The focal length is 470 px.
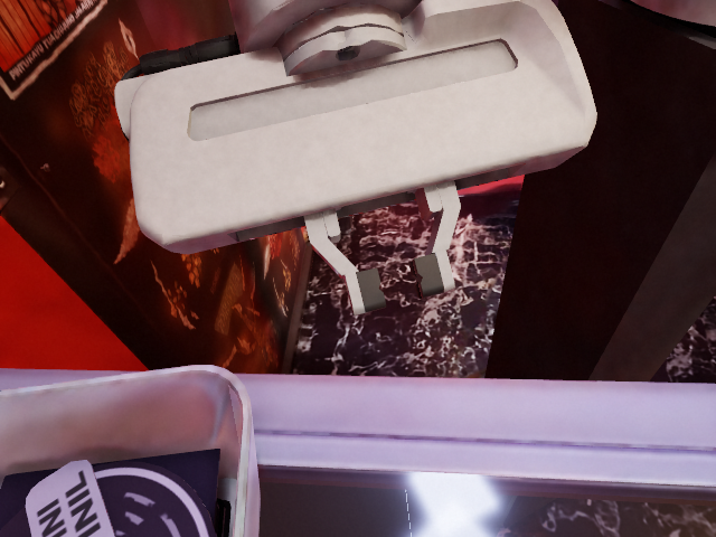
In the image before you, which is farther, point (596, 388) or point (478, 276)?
point (478, 276)

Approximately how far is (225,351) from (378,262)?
684 millimetres

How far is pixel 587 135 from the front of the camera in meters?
0.204

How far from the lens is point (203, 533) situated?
10.7 centimetres

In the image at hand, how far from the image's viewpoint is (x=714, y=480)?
0.382 feet

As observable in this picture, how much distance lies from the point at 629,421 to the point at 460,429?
0.045m

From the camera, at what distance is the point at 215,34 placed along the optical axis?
2.907 ft

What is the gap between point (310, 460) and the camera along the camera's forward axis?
0.130m

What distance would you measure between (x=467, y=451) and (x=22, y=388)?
0.356 feet

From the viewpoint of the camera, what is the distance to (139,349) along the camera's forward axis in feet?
2.140

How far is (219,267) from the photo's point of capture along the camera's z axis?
88.9 centimetres

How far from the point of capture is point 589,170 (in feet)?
1.183

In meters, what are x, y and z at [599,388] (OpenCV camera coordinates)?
(0.068, 0.034, 0.134)

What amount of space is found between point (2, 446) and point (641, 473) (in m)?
0.158

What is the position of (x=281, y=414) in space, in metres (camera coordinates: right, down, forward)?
(-0.023, 0.043, 0.140)

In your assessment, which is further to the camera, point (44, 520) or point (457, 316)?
point (457, 316)

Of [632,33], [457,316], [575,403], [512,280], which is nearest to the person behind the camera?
[575,403]
